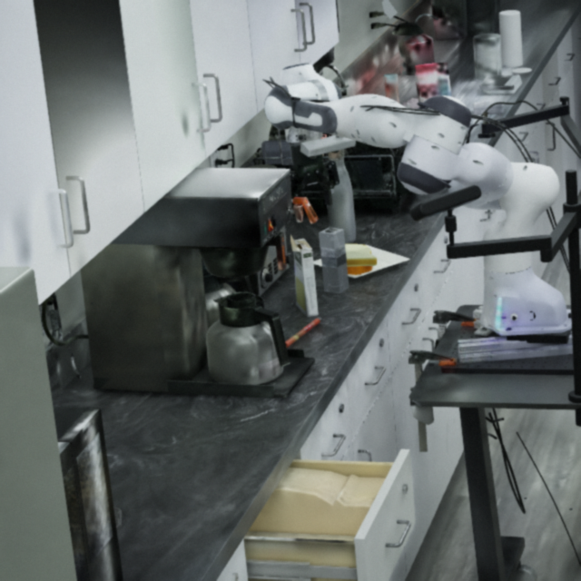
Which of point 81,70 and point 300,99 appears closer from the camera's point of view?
point 81,70

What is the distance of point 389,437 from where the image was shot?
4596mm

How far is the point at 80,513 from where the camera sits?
3015 mm

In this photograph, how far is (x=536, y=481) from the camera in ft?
17.979

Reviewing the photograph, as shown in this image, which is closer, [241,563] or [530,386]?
[241,563]

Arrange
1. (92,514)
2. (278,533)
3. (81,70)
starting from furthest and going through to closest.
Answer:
(278,533), (81,70), (92,514)

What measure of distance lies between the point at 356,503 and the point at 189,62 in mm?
1020

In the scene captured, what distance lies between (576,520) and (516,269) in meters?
1.162

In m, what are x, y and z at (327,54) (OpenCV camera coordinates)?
(0.107, -0.689, 5.467)

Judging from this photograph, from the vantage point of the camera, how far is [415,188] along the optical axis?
13.203ft

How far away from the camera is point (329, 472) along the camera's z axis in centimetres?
379.3

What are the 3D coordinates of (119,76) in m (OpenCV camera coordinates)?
(-0.330, -0.412, 3.616)

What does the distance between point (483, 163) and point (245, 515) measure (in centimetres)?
102.3

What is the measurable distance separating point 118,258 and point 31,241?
0.742 metres

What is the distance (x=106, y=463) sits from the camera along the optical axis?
10.252 feet

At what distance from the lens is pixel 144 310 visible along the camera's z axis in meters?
3.988

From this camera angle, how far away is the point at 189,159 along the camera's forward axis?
157.67 inches
